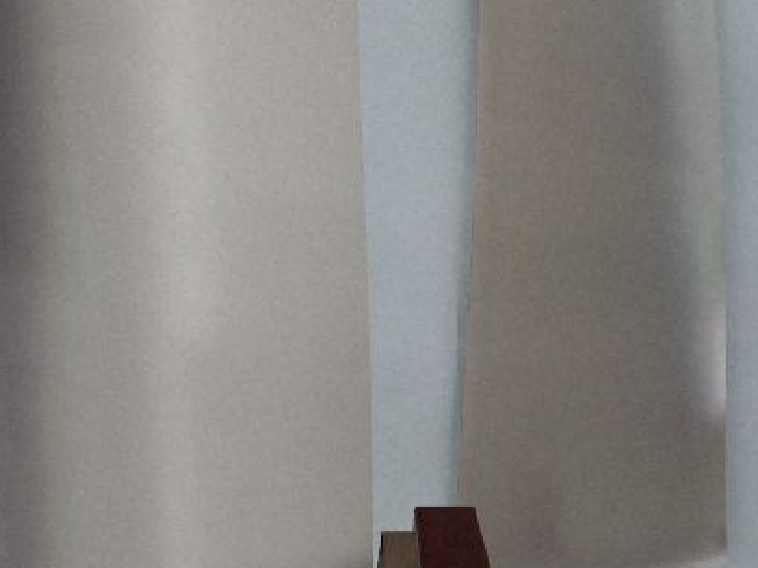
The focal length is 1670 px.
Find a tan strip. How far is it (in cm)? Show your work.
Location: (634, 485)
Opposite edges: (470, 284), (726, 282)
Apparent span = √((726 − 470)² + (284 − 282)²) = 256 px
Actual span ≈ 3.4 cm
Depth = focal length × actual span ÷ apparent span = 1670 × 3.4 ÷ 256 = 22.2 cm
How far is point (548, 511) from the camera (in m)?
0.24
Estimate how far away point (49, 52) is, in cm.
7.9
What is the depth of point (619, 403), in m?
0.23
